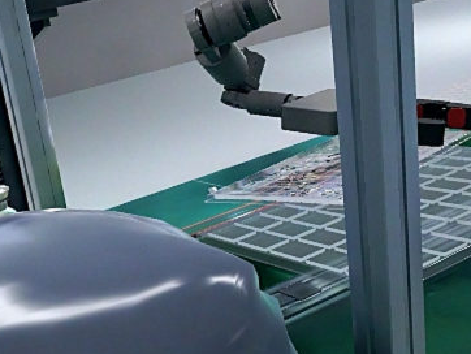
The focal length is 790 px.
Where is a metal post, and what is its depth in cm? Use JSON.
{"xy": [31, 142], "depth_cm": 103.1}
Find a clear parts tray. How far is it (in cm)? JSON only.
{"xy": [228, 194], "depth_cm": 133.3}
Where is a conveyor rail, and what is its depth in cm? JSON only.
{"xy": [328, 289], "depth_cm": 95.7}
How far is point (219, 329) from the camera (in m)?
0.501
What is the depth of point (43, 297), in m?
0.509
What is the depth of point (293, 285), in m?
0.979
